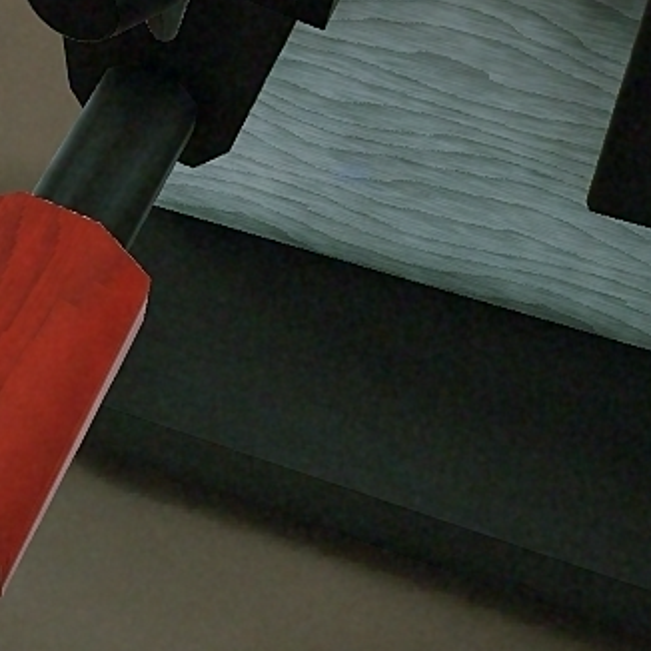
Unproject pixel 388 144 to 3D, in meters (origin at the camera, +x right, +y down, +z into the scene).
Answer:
(0.011, -0.033, 0.239)

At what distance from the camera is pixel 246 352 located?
0.26 m

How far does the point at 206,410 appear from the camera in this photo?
0.821 ft

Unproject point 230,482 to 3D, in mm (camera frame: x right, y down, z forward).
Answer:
(-19, 31, 257)

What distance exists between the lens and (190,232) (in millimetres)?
275

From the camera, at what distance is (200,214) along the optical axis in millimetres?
276

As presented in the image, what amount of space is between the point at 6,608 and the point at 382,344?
90 mm

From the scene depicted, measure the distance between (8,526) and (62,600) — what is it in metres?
0.13

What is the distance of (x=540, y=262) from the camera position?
251 mm

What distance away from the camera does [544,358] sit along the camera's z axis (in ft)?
0.85

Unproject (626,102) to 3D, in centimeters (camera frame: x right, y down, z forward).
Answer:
(3.5, -2.6, 15.3)

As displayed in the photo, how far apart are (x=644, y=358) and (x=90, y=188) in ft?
0.49

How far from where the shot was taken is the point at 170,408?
25.0 centimetres

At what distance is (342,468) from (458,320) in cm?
4.1

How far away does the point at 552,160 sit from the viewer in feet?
0.75

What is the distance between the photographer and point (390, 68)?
224mm
